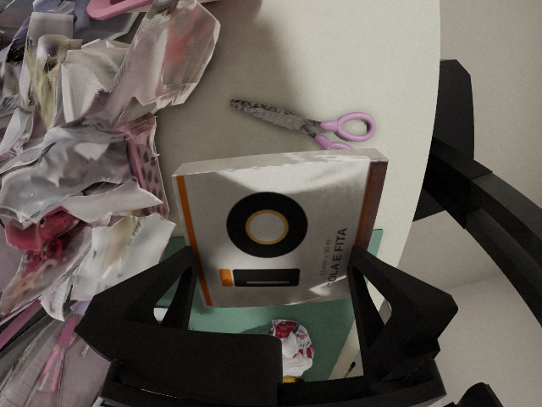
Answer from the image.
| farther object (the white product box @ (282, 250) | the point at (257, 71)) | point at (257, 71) |
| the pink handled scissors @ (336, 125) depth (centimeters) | 23 |
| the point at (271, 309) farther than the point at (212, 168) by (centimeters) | 26 |
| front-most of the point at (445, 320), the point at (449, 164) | point at (445, 320) |
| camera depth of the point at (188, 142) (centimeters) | 24 |
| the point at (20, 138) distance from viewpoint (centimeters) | 18 |
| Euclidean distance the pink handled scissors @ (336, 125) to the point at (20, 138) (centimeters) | 37 |
